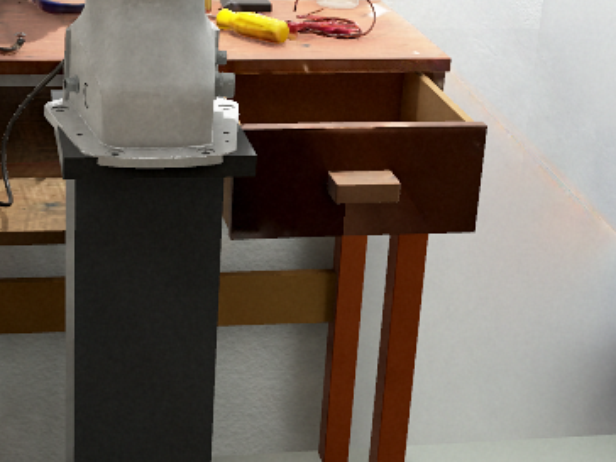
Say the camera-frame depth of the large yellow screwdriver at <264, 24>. 1.66 metres, roughly.
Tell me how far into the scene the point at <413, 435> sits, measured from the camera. Approximately 2.23 metres.
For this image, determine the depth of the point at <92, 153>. It's roughly 1.20 metres from the lens.
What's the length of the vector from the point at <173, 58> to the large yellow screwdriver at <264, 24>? About 0.45 metres apart.
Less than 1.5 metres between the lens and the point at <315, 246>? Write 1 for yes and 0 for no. 0
